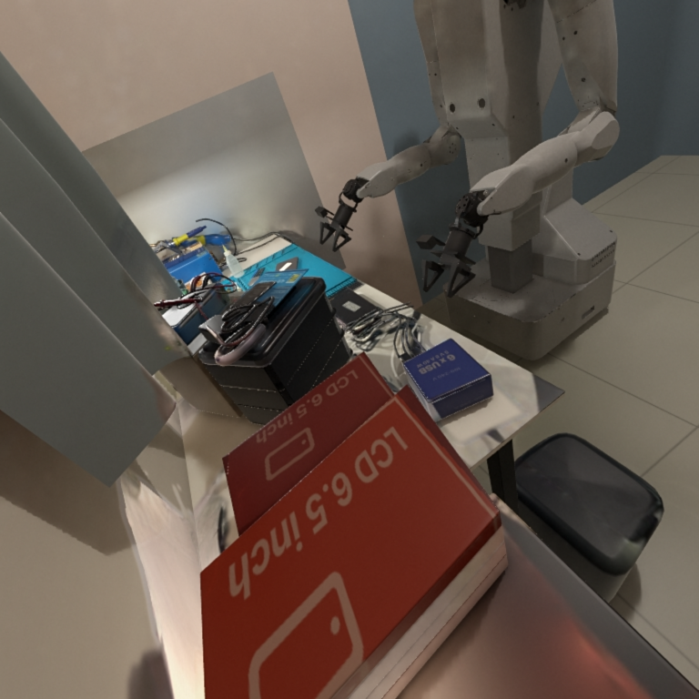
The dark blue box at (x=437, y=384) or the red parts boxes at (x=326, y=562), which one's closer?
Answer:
the red parts boxes
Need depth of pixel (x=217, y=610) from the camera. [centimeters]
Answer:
30 centimetres
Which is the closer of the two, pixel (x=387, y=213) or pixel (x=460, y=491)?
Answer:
pixel (x=460, y=491)
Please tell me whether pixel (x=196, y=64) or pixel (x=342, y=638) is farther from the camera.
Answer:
pixel (x=196, y=64)
